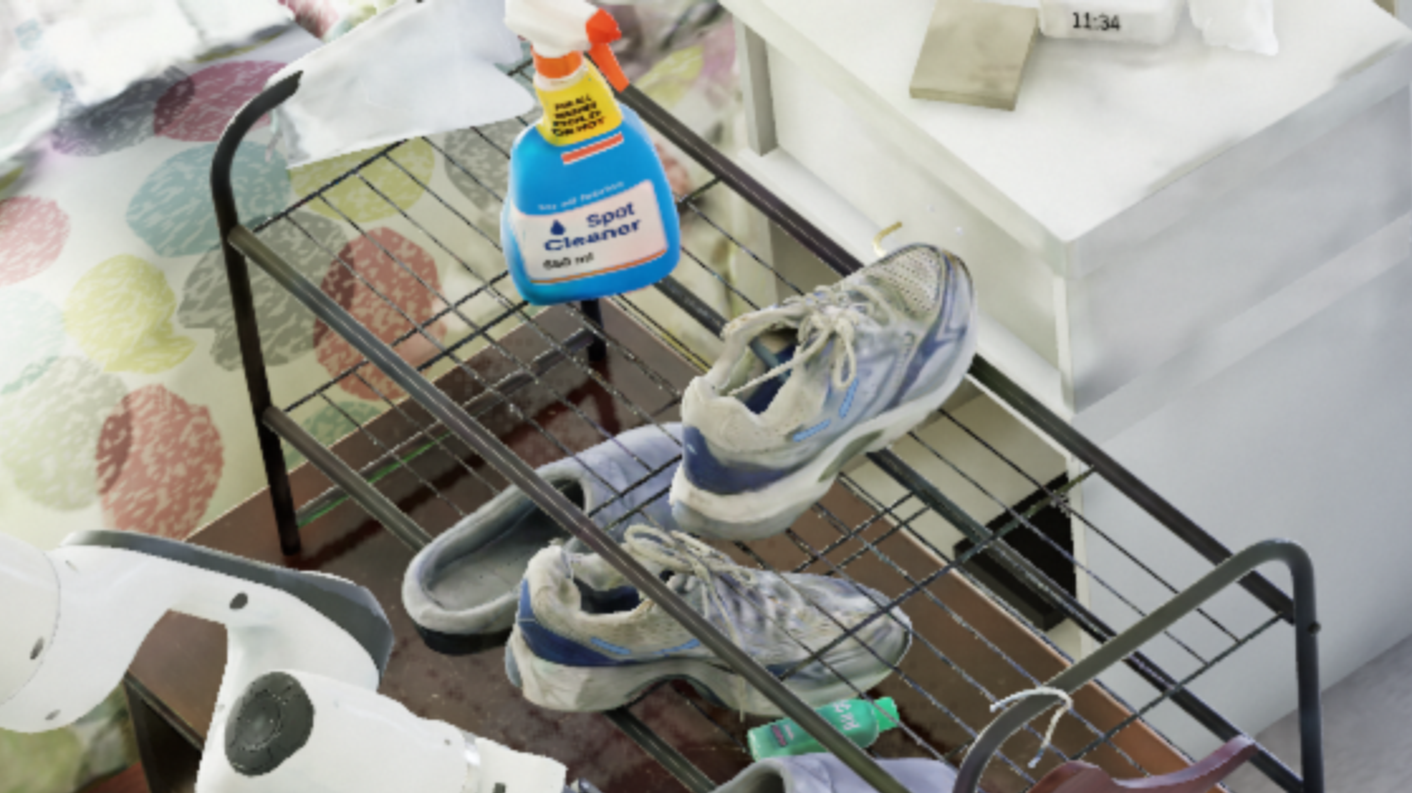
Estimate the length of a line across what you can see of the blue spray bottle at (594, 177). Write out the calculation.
Physical size ≈ 10.8 cm
Edge pixels: (505, 200), (661, 161)
Size in the image = √((661 - 505)² + (200 - 161)²) = 161 px
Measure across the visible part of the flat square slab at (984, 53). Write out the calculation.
Physical size ≈ 8.8 cm
Edge pixels: (921, 45), (1029, 60)
Size in the image = √((1029 - 921)² + (60 - 45)²) = 109 px
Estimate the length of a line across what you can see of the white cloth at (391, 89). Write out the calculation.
Physical size ≈ 9.0 cm
Edge pixels: (374, 15), (402, 138)
Size in the image = √((402 - 374)² + (138 - 15)²) = 126 px
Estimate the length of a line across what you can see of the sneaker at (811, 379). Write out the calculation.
Physical size ≈ 12.2 cm
Edge pixels: (757, 311), (867, 451)
Size in the image = √((867 - 757)² + (451 - 311)²) = 178 px
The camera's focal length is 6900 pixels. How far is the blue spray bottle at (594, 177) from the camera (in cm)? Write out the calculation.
Depth = focal length · physical size / size in the image = 6900 · 10.8 / 161 = 462.9 cm
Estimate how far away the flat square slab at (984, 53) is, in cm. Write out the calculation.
Depth = focal length · physical size / size in the image = 6900 · 8.8 / 109 = 557.1 cm
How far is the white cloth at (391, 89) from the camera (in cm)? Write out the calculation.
Depth = focal length · physical size / size in the image = 6900 · 9.0 / 126 = 492.9 cm
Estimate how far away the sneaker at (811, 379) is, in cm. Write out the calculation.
Depth = focal length · physical size / size in the image = 6900 · 12.2 / 178 = 472.9 cm
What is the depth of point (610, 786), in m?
4.837
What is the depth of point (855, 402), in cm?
454.0
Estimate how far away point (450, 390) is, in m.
5.119
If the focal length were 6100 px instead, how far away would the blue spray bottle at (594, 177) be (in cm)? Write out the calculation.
Depth = focal length · physical size / size in the image = 6100 · 10.8 / 161 = 409.2 cm
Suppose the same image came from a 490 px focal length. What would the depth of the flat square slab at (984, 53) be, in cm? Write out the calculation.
Depth = focal length · physical size / size in the image = 490 · 8.8 / 109 = 39.6 cm
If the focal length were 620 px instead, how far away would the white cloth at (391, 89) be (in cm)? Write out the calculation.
Depth = focal length · physical size / size in the image = 620 · 9.0 / 126 = 44.3 cm
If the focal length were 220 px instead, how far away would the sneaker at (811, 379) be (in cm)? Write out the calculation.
Depth = focal length · physical size / size in the image = 220 · 12.2 / 178 = 15.1 cm
